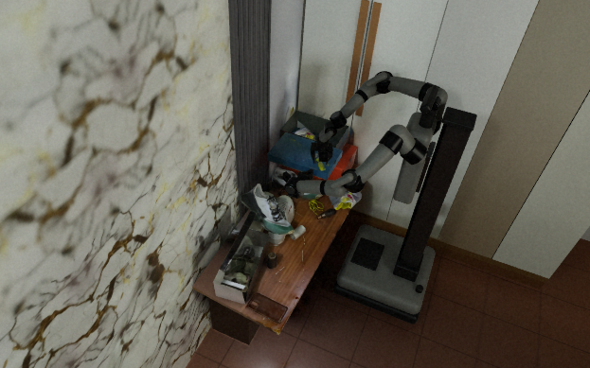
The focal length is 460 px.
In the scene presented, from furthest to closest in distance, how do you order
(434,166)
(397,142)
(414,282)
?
(414,282) > (434,166) > (397,142)

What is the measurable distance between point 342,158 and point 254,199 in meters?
0.62

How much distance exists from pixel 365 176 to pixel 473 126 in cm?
47.6

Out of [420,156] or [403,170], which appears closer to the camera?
[420,156]

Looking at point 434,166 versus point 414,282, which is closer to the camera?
point 434,166

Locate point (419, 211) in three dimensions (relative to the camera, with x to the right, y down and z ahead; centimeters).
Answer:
(60.3, 13.4, 222.7)

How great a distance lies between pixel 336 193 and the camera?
189.6 cm

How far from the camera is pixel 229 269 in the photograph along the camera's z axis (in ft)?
6.65

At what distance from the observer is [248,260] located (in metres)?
2.09

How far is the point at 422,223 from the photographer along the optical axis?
2.27 m

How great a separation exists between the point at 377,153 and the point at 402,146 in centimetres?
10.5

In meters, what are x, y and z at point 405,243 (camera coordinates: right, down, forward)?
(0.582, 0.314, 2.406)

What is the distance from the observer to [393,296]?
2451 mm

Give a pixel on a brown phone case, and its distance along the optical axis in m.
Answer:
[259, 305], 1.973 m

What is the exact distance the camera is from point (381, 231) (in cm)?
278.4

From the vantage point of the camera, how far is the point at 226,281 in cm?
193.6

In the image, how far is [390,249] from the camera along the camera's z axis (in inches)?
105.66

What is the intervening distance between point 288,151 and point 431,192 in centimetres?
72.5
